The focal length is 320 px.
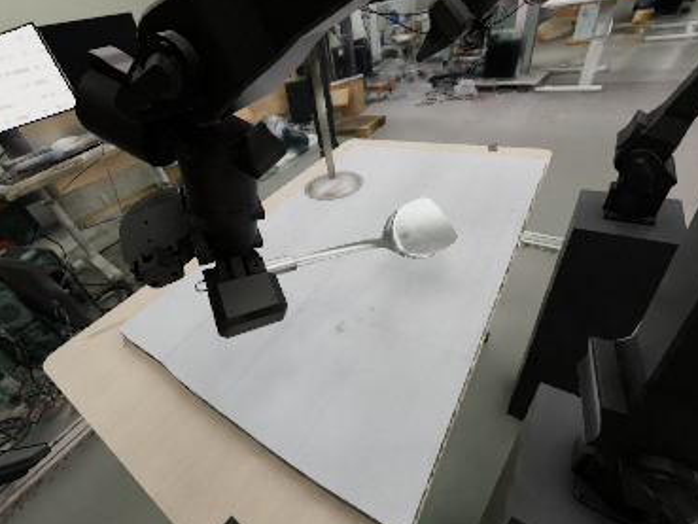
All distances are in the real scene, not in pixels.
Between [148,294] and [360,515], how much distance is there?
0.527 m

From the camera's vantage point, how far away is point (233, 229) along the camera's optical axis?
0.854 ft

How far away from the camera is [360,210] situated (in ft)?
2.297

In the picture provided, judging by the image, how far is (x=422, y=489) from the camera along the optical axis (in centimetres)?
30.5

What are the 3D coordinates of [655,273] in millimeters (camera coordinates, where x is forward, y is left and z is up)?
(551, -484, -18)

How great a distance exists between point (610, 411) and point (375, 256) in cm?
39.9

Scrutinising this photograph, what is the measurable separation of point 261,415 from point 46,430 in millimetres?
1275

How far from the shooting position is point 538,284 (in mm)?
1357

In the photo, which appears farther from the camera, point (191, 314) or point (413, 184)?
point (413, 184)

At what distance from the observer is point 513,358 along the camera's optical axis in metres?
1.120

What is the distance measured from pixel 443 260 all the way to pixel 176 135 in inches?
17.22

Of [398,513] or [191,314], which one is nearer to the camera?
[398,513]

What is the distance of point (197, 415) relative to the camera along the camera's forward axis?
403 millimetres

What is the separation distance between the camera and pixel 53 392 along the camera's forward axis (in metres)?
1.166

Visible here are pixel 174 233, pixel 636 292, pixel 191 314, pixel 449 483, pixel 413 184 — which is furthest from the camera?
pixel 449 483

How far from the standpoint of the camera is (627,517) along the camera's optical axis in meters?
0.272

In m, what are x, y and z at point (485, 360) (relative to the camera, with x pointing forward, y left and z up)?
(1.125, -0.448, -0.330)
